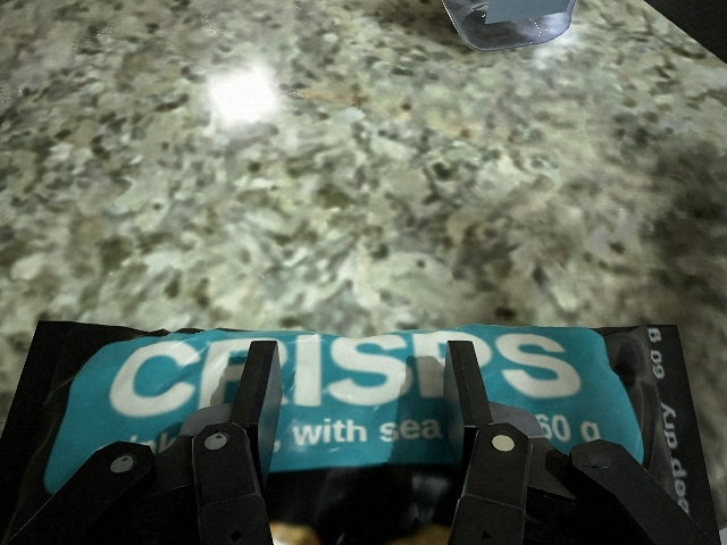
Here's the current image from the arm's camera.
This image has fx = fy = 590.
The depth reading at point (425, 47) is 32.5 centimeters.
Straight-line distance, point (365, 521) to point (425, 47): 25.6 centimeters.
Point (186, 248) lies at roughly 25.2 centimeters from the camera.
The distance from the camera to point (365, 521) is 15.7 centimeters.
